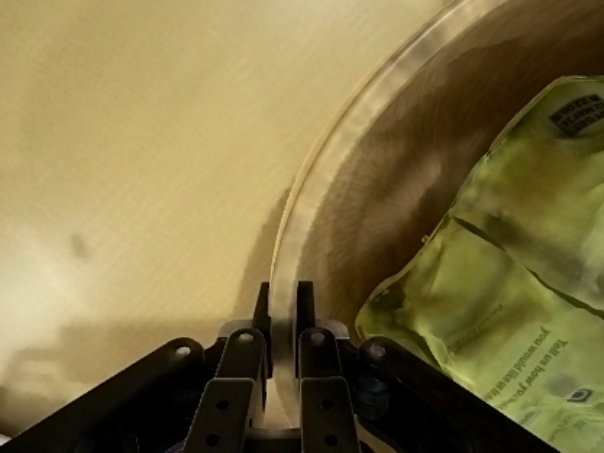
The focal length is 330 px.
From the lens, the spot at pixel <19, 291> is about 9.6 inches away.
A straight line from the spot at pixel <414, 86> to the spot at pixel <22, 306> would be 12.0 inches long.
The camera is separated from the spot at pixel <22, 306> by 9.8 inches.
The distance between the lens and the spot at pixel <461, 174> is 9.5 inches.
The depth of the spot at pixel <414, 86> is 6.6 inches.
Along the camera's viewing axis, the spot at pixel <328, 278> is 8.4 inches out.
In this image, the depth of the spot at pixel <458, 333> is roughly 7.2 inches.
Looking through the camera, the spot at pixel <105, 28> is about 7.6 inches away.
